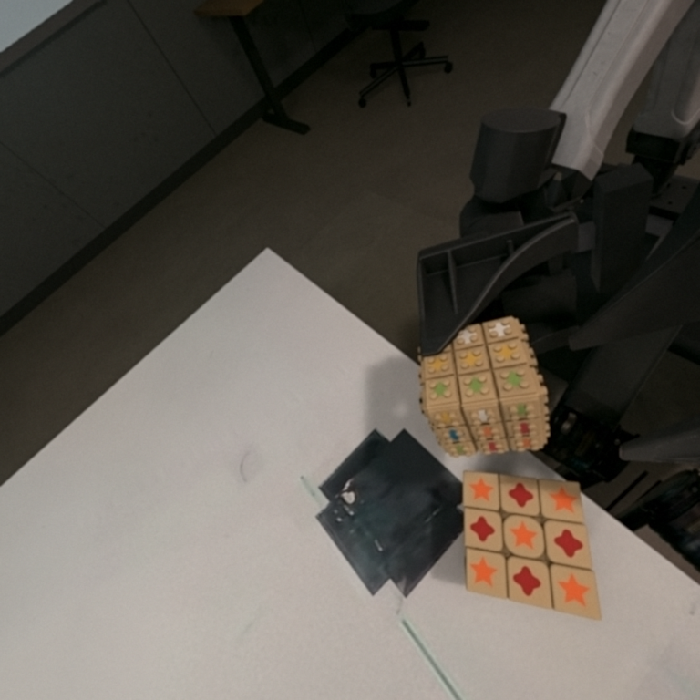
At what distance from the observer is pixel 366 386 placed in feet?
1.52

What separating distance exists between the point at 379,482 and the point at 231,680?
25.9 cm

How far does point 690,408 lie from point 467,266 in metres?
1.17

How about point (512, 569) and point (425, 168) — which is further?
point (425, 168)

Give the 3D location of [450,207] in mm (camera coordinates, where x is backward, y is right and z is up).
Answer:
(-1607, 494, 699)

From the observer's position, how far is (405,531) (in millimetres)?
366

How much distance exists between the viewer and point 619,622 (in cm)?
28.4

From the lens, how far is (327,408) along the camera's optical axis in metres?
0.47

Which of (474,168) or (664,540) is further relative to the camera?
(664,540)

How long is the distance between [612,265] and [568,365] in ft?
2.91

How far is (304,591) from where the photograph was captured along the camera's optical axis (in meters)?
0.37

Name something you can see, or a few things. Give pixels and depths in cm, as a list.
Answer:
- bigger cube [535,568]: 25.0 cm

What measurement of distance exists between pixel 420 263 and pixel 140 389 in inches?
23.29

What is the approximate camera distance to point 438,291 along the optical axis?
23.5 centimetres

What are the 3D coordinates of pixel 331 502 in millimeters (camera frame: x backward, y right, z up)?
(-406, -23, -189)

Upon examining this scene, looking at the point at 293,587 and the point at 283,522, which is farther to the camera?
the point at 283,522

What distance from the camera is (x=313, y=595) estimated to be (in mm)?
366

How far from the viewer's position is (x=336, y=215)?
73.13 inches
